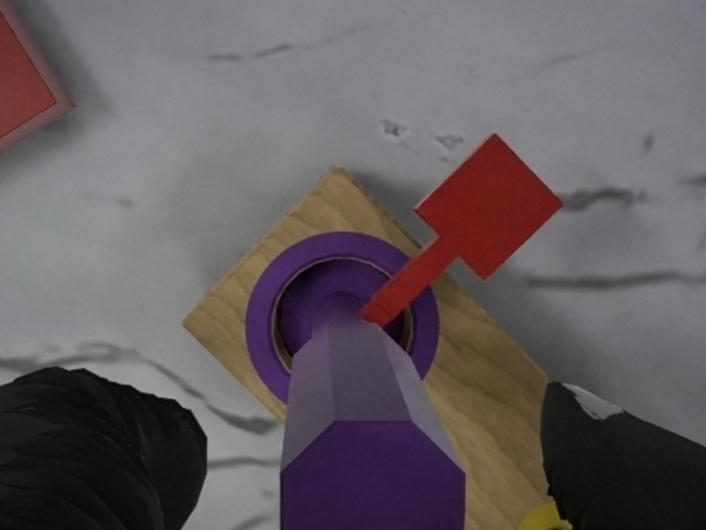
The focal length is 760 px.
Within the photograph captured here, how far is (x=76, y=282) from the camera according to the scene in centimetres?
22.8

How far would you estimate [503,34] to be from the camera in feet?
0.734

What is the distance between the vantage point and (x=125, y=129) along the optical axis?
0.728ft

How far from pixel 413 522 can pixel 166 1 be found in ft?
0.580

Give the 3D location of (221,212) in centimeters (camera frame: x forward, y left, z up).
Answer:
(22.7, 4.0, 1.6)

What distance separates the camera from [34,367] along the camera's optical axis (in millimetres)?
231

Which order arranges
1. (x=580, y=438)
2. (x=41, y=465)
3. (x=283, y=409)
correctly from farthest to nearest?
(x=283, y=409)
(x=580, y=438)
(x=41, y=465)

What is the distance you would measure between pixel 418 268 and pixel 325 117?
7.6 cm

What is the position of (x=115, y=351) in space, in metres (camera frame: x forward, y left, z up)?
(0.231, 0.073, -0.027)

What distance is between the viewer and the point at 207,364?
0.233 meters

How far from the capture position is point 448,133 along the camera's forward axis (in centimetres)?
22.7

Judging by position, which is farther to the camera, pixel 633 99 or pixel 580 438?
pixel 633 99

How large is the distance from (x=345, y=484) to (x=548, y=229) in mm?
158

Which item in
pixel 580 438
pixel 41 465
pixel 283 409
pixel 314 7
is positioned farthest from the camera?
pixel 314 7

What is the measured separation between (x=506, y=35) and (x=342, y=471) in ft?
0.553

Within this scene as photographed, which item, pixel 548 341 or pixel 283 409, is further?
pixel 548 341

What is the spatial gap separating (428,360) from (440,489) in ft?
0.327

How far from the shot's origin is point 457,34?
0.732 feet

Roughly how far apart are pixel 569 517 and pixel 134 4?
18.7cm

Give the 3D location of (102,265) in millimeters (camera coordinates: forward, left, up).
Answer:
(227, 76, 0)

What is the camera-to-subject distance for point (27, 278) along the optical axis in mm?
227

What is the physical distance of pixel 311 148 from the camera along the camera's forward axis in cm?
22.6
